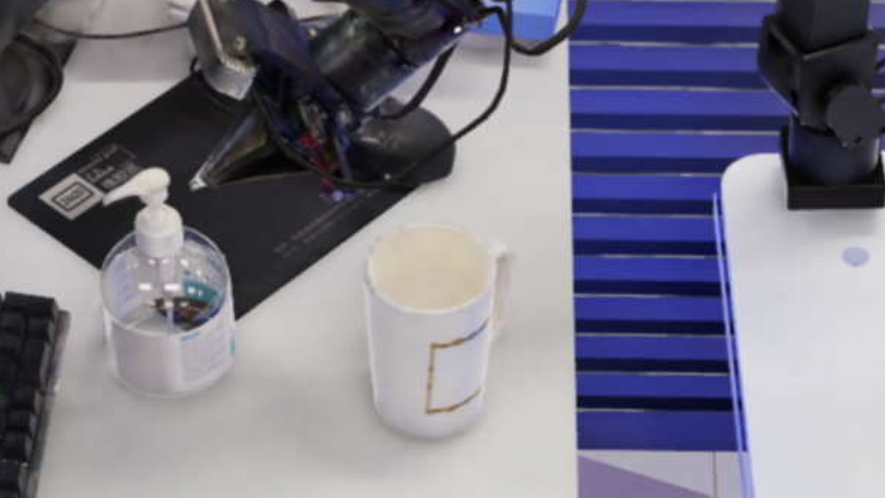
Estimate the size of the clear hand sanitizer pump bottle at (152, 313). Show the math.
True size ~ 8.6 cm
Edges: (102, 320), (233, 304)
Size in the image = sqrt((233 - 102)**2 + (320 - 304)**2) = 132 px
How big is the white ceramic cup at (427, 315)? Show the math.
True size ~ 14.0 cm
Edges: (404, 433), (447, 222)
Size in the image = sqrt((447 - 404)**2 + (433 - 222)**2) = 215 px
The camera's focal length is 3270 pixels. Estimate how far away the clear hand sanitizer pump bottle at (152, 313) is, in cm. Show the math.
Depth = focal length * true size / size in the image = 3270 * 8.6 / 132 = 213.0 cm
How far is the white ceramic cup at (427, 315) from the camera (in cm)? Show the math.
Depth = focal length * true size / size in the image = 3270 * 14.0 / 215 = 212.9 cm
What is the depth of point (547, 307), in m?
2.21
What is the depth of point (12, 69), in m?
2.40
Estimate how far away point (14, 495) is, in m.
2.03
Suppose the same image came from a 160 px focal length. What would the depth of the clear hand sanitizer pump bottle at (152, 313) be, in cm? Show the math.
Depth = focal length * true size / size in the image = 160 * 8.6 / 132 = 10.4 cm
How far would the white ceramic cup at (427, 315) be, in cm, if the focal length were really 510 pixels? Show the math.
Depth = focal length * true size / size in the image = 510 * 14.0 / 215 = 33.2 cm
